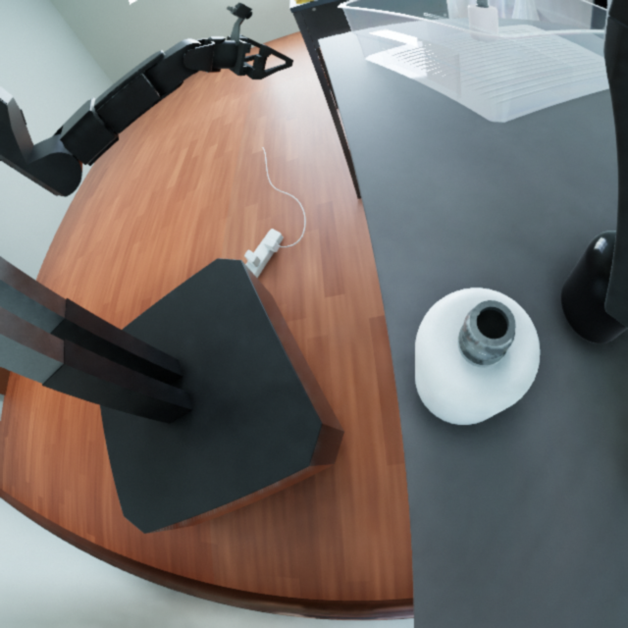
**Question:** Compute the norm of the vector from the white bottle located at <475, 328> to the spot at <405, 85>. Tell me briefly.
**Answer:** 8.6 in or so.

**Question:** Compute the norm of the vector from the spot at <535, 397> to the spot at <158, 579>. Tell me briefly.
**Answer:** 44.2 in or so.

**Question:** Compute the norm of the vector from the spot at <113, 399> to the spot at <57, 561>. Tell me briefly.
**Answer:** 31.1 in or so.

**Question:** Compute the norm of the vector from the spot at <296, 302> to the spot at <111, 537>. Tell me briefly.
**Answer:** 46.0 in or so.

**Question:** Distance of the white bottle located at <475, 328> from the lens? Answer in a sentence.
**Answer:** It's about 2.4 in away.

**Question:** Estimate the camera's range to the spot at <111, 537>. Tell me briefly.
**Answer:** 32.8 in, roughly.

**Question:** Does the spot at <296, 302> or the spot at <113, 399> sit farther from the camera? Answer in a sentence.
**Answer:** The spot at <296, 302> sits farther back.

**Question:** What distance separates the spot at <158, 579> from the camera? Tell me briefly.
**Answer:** 25.8 in, roughly.

